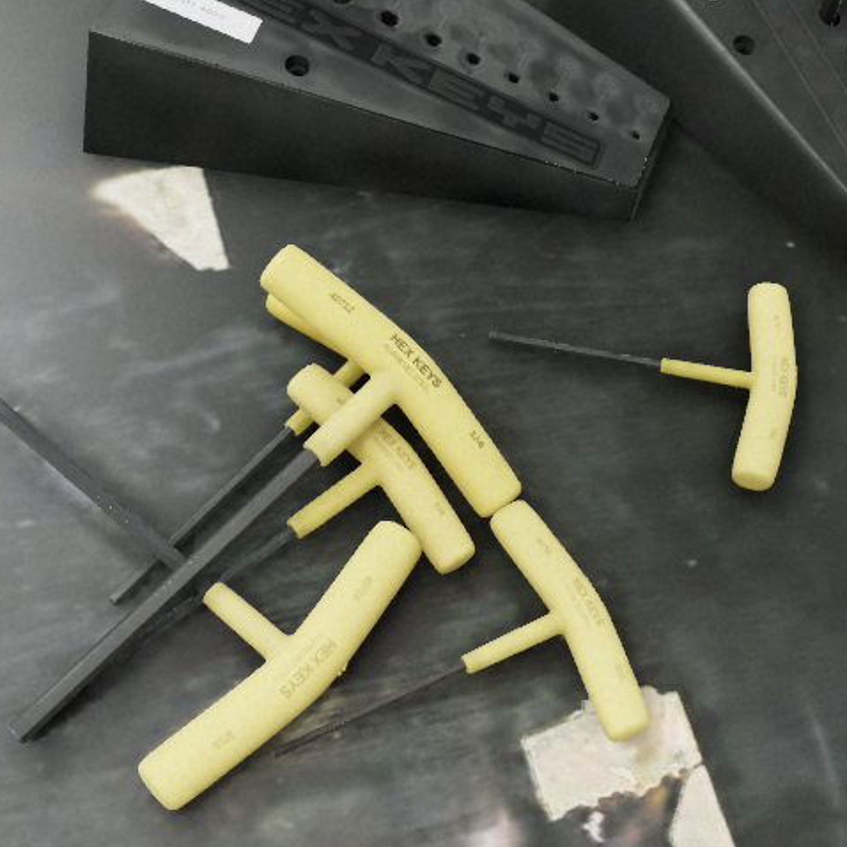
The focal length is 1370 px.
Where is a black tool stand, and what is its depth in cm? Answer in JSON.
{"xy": [280, 93], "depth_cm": 47.3}
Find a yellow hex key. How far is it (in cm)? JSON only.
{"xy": [397, 468], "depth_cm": 42.0}
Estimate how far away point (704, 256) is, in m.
0.497
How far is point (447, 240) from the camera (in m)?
0.489
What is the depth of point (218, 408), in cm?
44.4
